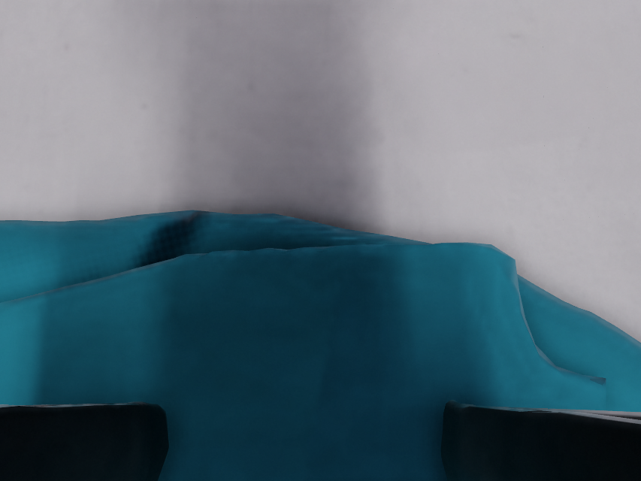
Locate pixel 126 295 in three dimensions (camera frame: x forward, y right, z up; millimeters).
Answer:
(114, -50, -14)

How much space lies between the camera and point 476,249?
0.109 m

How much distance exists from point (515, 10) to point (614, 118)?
0.047m

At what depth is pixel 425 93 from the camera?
13.9 centimetres

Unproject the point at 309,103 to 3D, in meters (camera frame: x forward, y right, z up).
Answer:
(0.140, -0.004, 0.044)

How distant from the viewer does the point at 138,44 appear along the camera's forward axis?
0.150 meters

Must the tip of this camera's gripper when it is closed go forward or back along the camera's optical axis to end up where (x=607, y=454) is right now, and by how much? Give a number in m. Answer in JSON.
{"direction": "back", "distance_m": 0.044}

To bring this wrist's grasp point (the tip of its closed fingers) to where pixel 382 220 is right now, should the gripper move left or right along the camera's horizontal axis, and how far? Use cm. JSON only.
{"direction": "right", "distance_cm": 2.1}

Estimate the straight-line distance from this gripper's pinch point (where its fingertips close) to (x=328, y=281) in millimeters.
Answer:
33

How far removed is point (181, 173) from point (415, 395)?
0.308ft

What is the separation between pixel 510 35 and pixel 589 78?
28mm

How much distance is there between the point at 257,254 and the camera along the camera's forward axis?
0.366 ft

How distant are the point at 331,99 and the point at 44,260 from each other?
0.318 feet

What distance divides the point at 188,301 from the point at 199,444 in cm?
3.3

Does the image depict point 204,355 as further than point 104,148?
No

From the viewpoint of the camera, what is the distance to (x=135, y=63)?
0.148 meters

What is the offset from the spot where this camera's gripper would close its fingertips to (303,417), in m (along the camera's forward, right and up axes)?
(0.020, -0.001, -0.012)

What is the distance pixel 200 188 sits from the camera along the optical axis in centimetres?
13.6

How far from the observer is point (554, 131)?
0.133 meters

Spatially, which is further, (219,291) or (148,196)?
(148,196)

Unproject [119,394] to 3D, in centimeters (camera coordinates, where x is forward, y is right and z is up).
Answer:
(10.8, -4.9, -3.7)

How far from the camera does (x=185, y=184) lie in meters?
0.137

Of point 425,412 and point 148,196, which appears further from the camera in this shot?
point 148,196

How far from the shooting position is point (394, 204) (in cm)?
13.1

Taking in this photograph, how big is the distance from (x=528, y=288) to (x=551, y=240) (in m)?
0.019
